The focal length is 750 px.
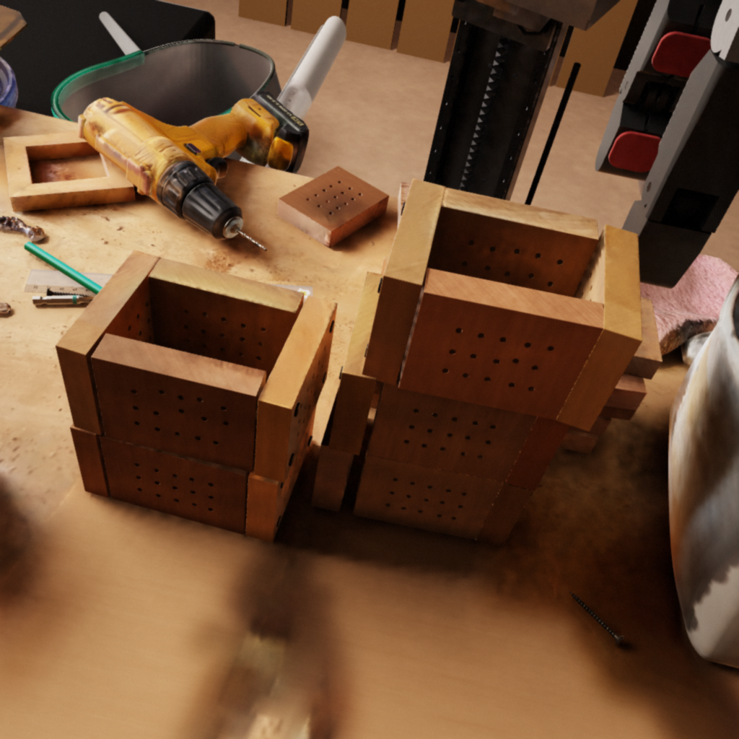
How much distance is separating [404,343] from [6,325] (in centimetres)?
35.3

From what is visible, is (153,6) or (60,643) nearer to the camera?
(60,643)

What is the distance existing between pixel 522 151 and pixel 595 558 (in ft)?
2.53

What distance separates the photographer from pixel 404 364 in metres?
0.39

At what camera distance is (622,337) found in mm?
353

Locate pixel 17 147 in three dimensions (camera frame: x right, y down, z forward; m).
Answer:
(-0.329, -0.208, 0.703)

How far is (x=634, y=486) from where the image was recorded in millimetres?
557

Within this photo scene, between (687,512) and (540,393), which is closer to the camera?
(540,393)

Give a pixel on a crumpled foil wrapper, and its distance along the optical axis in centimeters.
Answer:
(37, 232), 64.4 centimeters

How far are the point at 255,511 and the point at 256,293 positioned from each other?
0.436 feet

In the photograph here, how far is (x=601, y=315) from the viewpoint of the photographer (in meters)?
0.36

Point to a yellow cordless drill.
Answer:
(187, 172)

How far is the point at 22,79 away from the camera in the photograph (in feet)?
5.13

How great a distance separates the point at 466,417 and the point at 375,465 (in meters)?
0.07

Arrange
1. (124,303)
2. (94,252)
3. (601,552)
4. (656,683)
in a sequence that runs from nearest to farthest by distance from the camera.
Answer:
(124,303), (656,683), (601,552), (94,252)

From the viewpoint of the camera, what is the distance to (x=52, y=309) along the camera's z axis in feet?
1.94

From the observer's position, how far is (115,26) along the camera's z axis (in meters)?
1.50

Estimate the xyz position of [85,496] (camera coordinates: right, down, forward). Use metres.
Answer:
(-0.184, 0.082, 0.486)

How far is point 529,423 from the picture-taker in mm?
414
